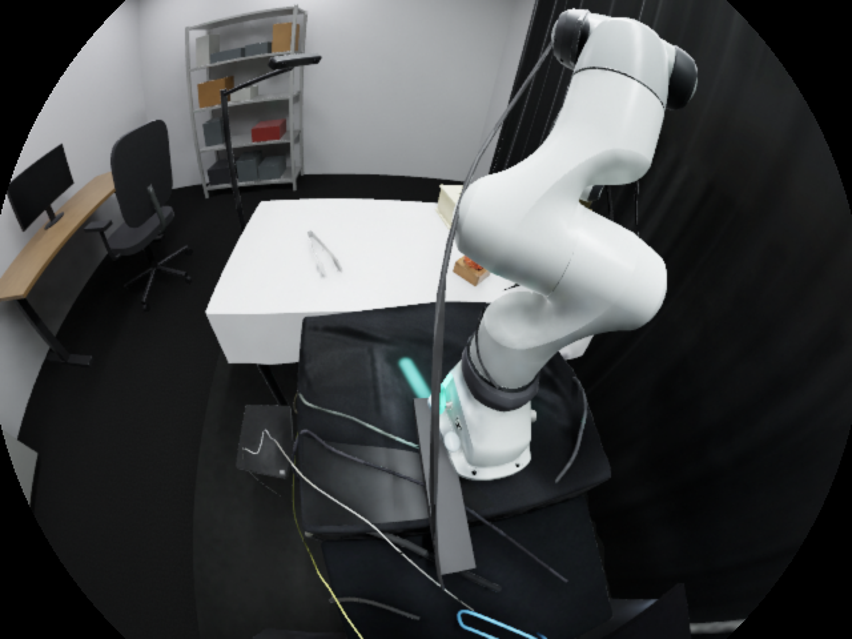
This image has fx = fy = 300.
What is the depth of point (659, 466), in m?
0.791
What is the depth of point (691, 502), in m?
0.598
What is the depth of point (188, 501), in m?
0.845
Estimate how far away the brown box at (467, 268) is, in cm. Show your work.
True size ≈ 10.1 cm
Endpoints: (455, 261), (484, 280)
Size in the image = √((484 - 455)² + (280 - 261)²) = 35 px
Depth = focal length · true size / size in the image = 300 · 10.1 / 35 = 86.6 cm
